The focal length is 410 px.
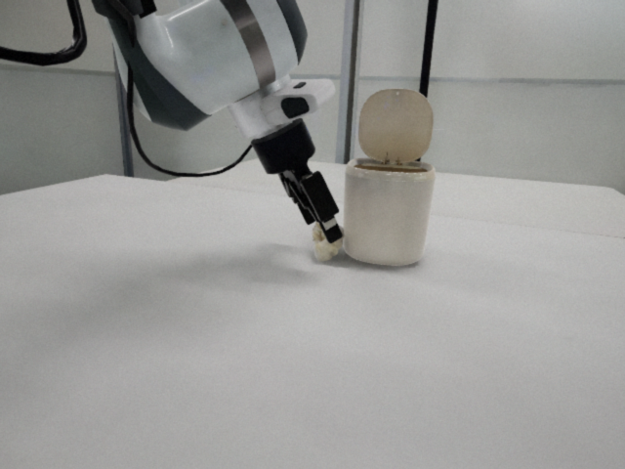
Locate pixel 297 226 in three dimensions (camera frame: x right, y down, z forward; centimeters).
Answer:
(-2.8, -1.6, 77.0)

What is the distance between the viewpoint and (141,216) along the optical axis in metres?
0.799

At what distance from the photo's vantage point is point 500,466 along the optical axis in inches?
10.93

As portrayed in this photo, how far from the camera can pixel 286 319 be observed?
451mm

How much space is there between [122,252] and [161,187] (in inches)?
18.15

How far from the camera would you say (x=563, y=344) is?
420mm

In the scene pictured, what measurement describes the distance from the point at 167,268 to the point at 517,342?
44.4cm

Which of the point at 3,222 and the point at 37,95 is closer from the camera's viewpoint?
the point at 3,222

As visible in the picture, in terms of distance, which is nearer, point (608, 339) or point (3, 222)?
point (608, 339)

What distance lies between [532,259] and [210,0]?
1.888ft

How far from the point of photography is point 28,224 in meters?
0.733

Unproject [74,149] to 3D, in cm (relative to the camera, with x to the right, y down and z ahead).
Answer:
(-97.3, -34.6, 167.4)

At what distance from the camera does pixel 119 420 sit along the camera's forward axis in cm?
30.6

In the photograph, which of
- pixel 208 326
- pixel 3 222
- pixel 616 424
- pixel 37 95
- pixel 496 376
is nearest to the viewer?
pixel 616 424

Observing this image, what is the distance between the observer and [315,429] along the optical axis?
0.996 ft

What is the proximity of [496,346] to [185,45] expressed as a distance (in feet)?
1.345

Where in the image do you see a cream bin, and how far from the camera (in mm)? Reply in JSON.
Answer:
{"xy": [390, 174], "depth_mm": 549}

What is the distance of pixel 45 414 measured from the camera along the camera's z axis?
309 millimetres
